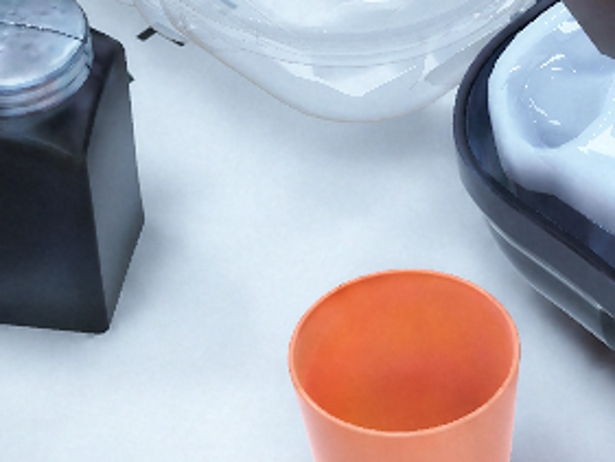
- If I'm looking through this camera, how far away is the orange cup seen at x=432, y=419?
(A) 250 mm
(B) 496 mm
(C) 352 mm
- B
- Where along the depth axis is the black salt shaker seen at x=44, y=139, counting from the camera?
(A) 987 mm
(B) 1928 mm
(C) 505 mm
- C
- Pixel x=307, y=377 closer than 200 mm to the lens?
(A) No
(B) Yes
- A
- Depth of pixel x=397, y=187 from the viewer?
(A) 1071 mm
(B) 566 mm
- B
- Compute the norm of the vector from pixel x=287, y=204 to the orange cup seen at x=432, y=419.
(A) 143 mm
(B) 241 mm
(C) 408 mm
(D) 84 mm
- D
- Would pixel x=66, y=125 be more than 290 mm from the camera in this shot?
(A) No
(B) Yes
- B
